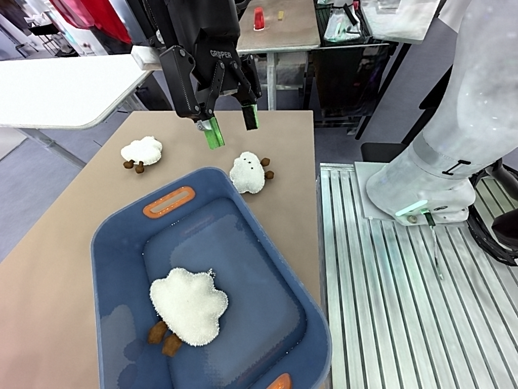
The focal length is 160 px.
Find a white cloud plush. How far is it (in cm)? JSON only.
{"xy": [138, 150], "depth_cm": 38.7}
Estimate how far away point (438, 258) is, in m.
0.376
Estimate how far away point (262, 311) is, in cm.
22.6
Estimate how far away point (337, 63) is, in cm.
98.7
